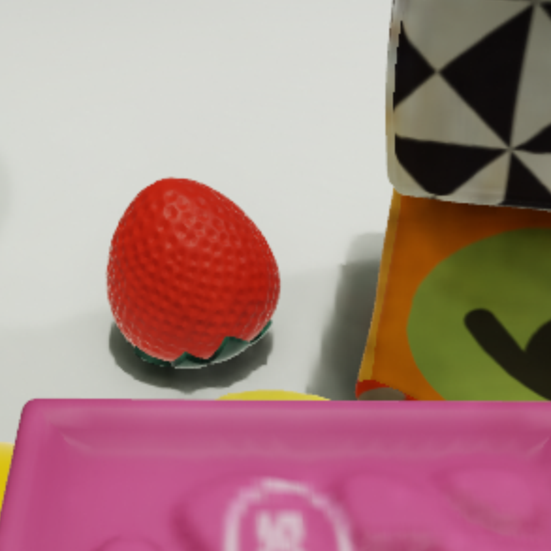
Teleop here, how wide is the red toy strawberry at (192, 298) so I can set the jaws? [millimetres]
approximately 44 millimetres
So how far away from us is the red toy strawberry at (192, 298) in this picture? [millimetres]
approximately 226 millimetres
